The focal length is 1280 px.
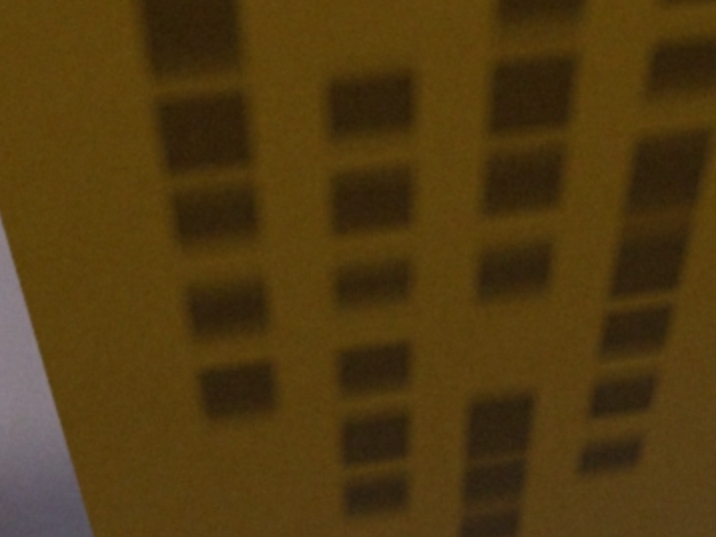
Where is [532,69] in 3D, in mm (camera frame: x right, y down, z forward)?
(9, -10, 66)

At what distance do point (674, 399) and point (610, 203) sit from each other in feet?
0.071

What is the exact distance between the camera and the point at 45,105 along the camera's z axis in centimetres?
6.3

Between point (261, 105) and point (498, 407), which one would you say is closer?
point (261, 105)

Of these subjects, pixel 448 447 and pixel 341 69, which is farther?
pixel 448 447

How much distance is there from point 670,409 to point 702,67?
0.031m

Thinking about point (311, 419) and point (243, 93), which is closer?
point (243, 93)

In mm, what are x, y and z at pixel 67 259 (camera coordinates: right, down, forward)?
(-16, -1, 71)

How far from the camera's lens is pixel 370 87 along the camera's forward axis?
0.066 m

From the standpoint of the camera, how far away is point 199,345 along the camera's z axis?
78 mm

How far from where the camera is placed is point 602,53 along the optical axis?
66 mm

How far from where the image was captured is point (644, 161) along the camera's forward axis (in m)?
0.073

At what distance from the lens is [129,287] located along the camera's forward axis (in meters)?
0.073

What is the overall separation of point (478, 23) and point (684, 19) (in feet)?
0.037

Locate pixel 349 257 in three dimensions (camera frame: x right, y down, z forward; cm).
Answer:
(0.0, -0.1, 7.4)

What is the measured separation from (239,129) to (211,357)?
0.71 inches

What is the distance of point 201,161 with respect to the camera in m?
0.067

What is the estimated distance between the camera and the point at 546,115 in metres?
0.069

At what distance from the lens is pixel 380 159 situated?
6.9 centimetres
